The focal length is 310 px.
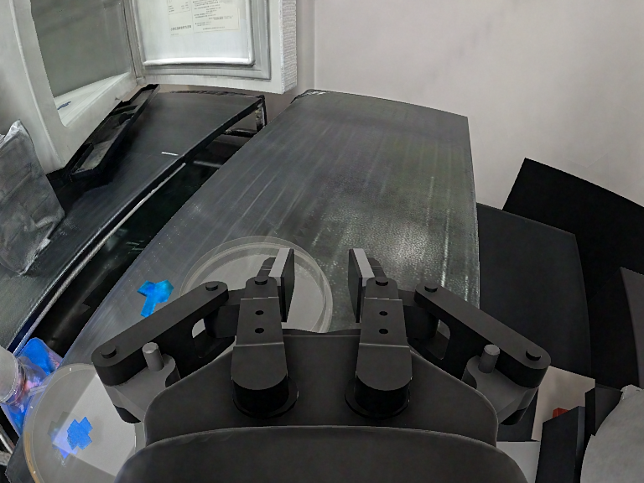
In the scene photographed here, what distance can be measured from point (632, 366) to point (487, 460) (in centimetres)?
62.1

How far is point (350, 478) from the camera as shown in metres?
0.022

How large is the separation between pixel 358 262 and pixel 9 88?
0.358 m

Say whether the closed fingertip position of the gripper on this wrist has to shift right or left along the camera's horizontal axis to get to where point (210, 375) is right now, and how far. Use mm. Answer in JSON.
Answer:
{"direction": "left", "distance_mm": 27}

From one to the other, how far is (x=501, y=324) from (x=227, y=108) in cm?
44.3

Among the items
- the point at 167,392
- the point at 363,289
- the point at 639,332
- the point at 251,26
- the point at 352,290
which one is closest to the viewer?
the point at 167,392

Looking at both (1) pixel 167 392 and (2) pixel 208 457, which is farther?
(1) pixel 167 392

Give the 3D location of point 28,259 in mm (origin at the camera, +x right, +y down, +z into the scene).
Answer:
(-288, 18, 204)

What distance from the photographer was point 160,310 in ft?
0.303

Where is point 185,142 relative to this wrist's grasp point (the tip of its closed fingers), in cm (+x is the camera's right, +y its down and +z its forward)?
(-16.8, -13.6, 18.6)

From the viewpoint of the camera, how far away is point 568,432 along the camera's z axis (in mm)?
190

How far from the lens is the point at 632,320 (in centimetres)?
35.1

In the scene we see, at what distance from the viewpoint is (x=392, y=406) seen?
2.21 inches

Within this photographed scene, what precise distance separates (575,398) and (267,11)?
1.949 feet

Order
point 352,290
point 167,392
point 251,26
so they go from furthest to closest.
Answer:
point 251,26 > point 352,290 > point 167,392

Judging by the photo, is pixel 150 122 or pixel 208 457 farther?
pixel 150 122

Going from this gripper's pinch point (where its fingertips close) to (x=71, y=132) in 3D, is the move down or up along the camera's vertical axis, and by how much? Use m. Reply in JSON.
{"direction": "up", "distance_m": 0.139}

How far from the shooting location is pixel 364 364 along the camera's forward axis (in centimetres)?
6.2

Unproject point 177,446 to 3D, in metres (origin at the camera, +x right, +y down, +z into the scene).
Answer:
(-0.016, 0.023, 0.027)

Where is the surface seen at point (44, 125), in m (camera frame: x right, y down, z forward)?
(-0.278, -0.116, 0.203)

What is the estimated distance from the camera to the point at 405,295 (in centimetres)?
11.6

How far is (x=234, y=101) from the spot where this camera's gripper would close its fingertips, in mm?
390

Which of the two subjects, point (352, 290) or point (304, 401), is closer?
point (304, 401)

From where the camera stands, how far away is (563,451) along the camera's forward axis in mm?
181

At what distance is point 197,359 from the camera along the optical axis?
0.096 m

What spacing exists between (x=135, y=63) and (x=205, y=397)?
60.5 centimetres

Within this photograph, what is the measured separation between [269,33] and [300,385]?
14.63 inches
